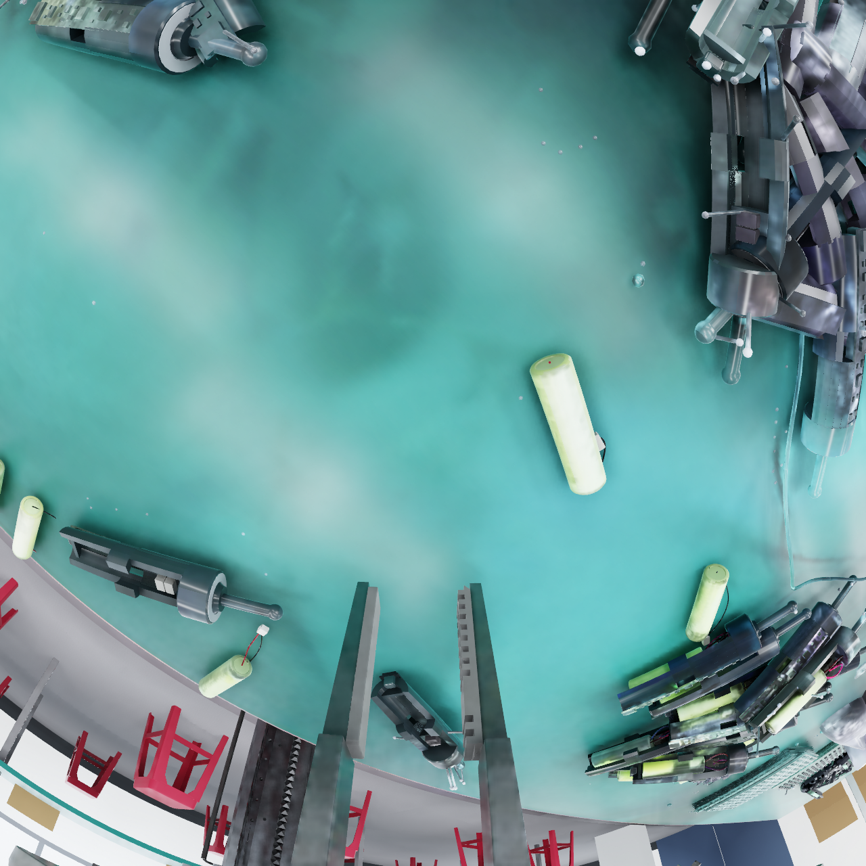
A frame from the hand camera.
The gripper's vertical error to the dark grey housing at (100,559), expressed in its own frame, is 0.031 m down.
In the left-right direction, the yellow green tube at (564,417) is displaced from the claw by 0.047 m to the right.
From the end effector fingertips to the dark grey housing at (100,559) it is 0.175 m.
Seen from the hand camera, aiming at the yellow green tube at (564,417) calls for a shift up.
